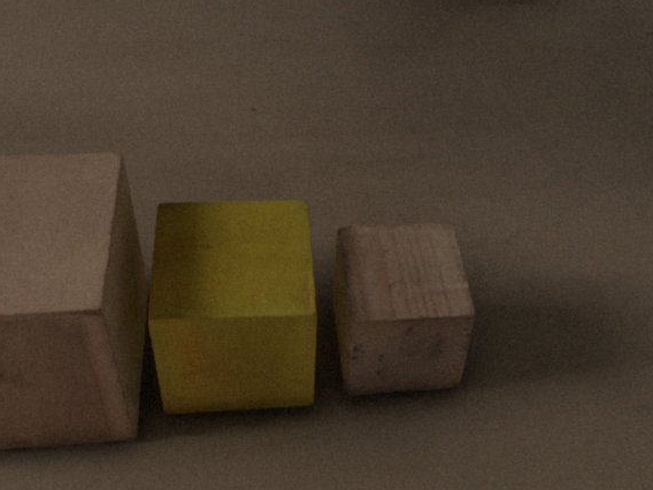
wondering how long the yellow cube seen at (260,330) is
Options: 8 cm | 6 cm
8 cm
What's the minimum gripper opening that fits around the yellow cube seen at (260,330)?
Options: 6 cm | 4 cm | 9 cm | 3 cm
6 cm
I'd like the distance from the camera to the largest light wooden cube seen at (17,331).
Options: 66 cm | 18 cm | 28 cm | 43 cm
28 cm
